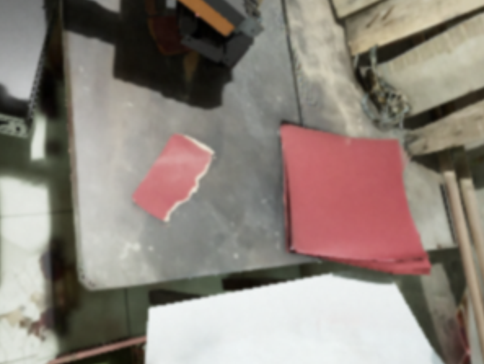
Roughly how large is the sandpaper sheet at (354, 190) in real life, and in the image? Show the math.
True span ~ 21.8 cm
Edge pixels: (350, 137), (360, 259)
Apparent span = sqrt((360 - 350)**2 + (259 - 137)**2) = 122 px
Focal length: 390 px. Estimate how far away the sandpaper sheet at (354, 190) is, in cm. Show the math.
Distance = focal length * true span / apparent span = 390 * 21.8 / 122 = 69.7 cm
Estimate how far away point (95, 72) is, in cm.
52.1
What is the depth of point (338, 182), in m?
0.685
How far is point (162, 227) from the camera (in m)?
0.525
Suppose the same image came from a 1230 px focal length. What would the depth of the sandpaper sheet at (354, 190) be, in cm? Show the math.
Distance = focal length * true span / apparent span = 1230 * 21.8 / 122 = 219.8 cm
